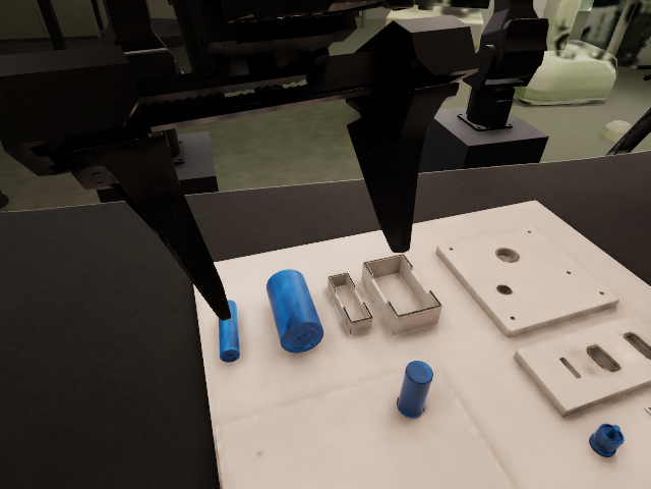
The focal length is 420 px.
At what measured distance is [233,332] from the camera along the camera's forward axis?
309mm

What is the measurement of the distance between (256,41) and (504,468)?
0.860ft

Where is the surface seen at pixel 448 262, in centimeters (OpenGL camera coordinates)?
(11.3, -1.6, -38.6)

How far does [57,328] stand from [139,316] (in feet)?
0.203

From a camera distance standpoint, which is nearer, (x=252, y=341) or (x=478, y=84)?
(x=252, y=341)

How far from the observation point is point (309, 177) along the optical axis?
202.4 cm

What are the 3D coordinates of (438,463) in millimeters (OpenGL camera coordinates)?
(64, -124, -238)

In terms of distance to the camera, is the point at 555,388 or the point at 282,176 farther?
the point at 282,176

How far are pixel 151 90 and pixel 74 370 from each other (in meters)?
0.249

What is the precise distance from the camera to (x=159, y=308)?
1.158 ft

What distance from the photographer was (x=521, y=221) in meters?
0.449

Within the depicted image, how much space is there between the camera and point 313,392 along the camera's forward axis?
0.938ft

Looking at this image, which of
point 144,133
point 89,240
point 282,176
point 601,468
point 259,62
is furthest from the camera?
point 282,176

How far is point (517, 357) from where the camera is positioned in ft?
1.006

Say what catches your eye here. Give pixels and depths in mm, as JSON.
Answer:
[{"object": "blue short cylinder", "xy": [409, 393], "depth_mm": 247}, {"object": "large blue cylinder", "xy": [300, 321], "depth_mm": 293}, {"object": "thin blue cylinder", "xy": [227, 348], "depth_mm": 296}, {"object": "blue stepped cylinder", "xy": [611, 435], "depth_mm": 250}]

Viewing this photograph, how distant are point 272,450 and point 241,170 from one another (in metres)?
1.928

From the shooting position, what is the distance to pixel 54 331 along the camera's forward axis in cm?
33.2

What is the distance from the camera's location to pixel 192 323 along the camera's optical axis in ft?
1.117
